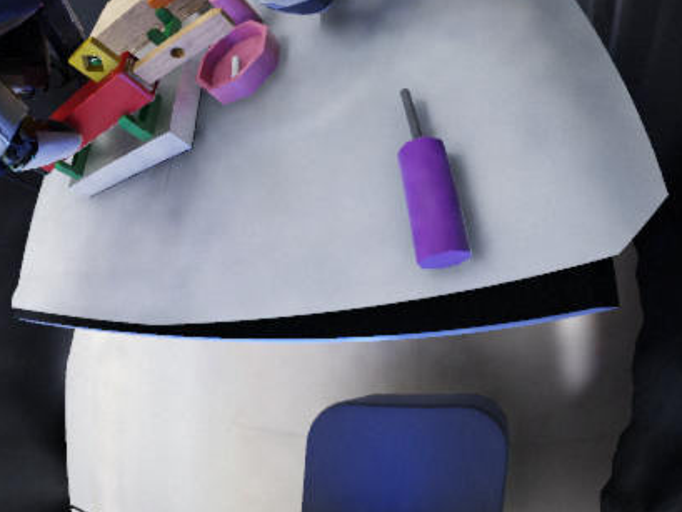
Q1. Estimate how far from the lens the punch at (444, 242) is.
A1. Roughly 0.121 m from the viewpoint.

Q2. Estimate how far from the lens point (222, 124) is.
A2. Roughly 0.213 m from the viewpoint.

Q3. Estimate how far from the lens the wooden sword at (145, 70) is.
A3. Roughly 0.167 m from the viewpoint.

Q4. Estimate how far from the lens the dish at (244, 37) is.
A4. Roughly 0.221 m from the viewpoint.

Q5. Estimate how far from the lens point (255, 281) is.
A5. Roughly 0.172 m from the viewpoint.

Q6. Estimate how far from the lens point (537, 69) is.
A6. Roughly 0.139 m from the viewpoint.

